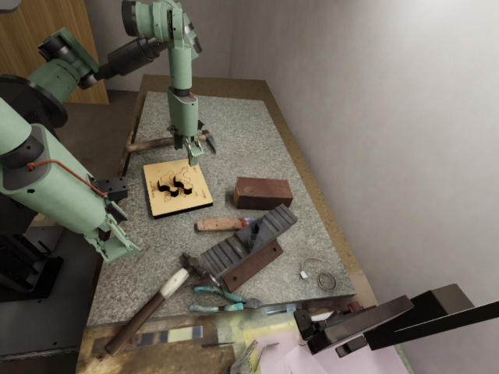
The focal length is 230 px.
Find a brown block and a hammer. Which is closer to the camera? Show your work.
Brown block: at (249, 188), depth: about 66.1 cm
Hammer: at (153, 142), depth: about 79.1 cm
Comparison: 66.1 < 79.1
Closer to the camera: brown block
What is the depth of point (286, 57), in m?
1.116
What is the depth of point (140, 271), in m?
0.523
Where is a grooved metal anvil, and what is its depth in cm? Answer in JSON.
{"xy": [228, 260], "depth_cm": 46.0}
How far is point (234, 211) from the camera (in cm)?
67.8
